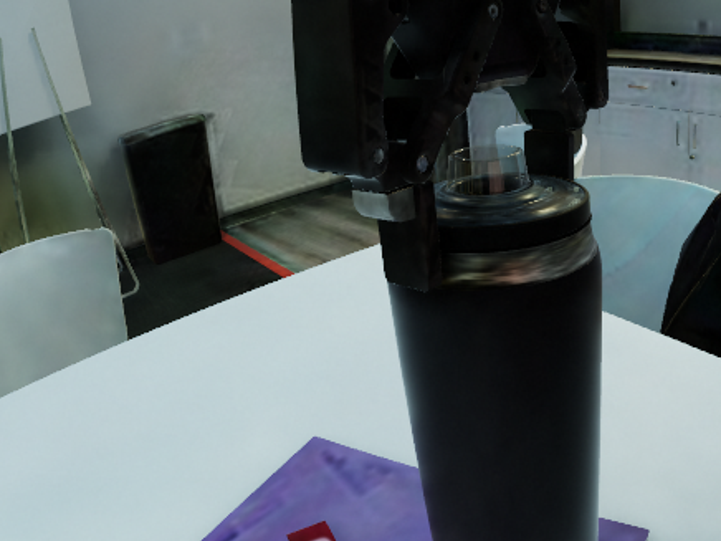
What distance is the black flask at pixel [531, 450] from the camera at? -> 23.5 cm or so.
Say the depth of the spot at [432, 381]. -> 23.9 cm.
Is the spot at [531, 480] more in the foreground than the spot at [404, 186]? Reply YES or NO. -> NO
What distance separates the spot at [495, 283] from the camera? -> The camera is 21.4 cm from the spot at [495, 283].
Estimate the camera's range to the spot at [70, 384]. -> It's about 68.5 cm away.
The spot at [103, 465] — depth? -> It's about 52.8 cm away.
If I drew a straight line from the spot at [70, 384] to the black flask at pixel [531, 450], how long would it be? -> approx 60.3 cm
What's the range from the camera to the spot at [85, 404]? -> The depth is 63.6 cm.
